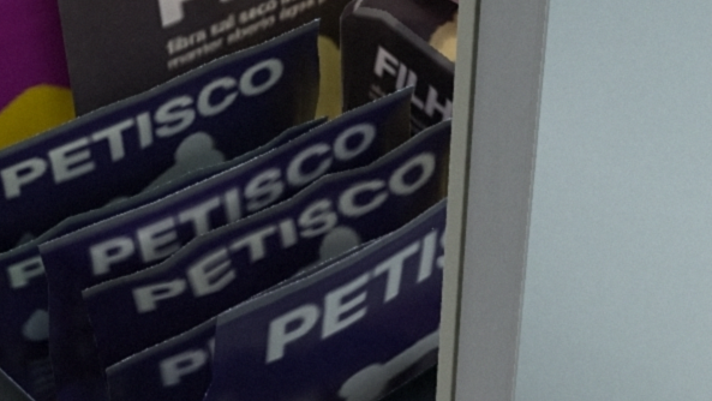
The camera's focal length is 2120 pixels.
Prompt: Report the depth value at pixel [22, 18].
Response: 58.3 cm

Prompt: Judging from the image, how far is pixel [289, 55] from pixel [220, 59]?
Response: 2.4 cm

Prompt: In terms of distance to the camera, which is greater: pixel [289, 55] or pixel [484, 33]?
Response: pixel [289, 55]

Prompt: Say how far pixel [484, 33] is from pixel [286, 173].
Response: 21.9 cm

